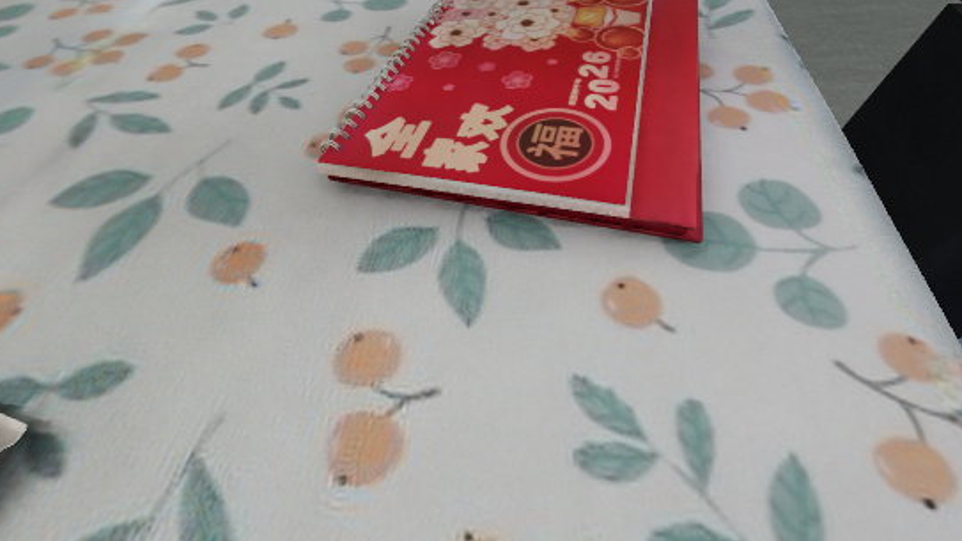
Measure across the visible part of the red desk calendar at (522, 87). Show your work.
Actual size ≈ 17.3 cm
Edges: (386, 64), (699, 117)
Size in pixels = sqrt((699 - 386)^2 + (117 - 64)^2) = 317 px
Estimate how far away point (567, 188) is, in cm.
14.7
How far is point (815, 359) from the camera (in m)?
0.121
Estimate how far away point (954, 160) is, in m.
0.239
